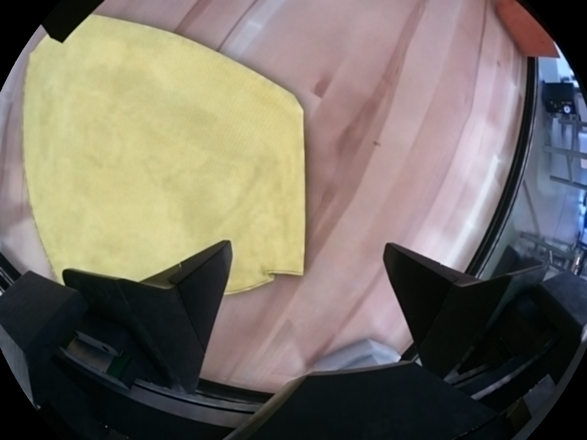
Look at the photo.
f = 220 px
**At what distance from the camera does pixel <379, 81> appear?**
145mm.

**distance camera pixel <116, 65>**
96mm.

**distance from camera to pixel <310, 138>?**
151mm.

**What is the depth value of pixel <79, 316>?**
28mm.

